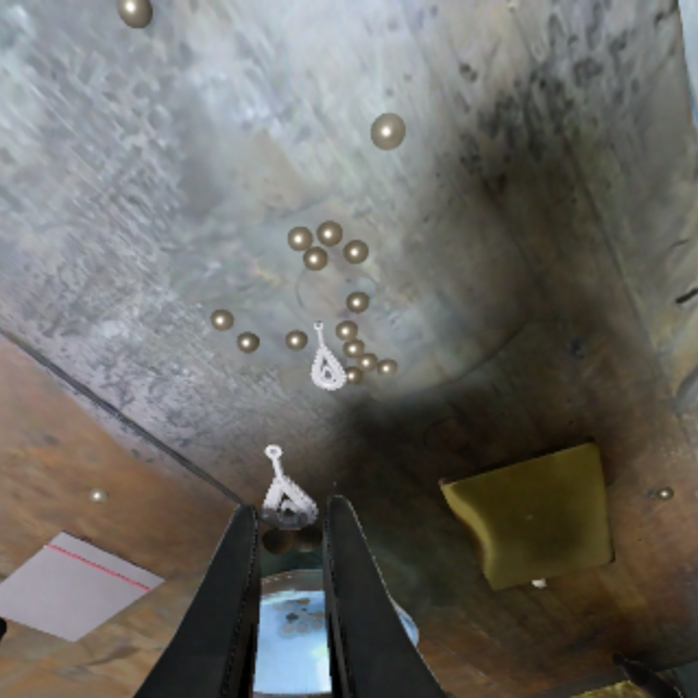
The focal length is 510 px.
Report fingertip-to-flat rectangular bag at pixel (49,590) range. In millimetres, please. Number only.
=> 178
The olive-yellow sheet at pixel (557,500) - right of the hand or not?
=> Yes.
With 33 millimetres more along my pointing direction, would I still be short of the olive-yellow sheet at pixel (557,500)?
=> Yes.
